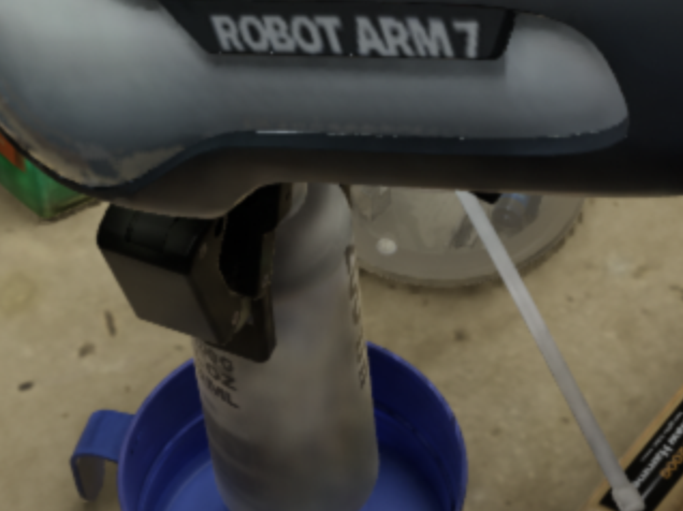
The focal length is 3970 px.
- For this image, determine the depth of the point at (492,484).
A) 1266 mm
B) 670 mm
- A
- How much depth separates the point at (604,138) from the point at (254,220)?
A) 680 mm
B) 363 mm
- B
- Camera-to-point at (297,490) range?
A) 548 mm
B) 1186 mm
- B
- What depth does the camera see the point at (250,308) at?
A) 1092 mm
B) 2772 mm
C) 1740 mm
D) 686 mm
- A
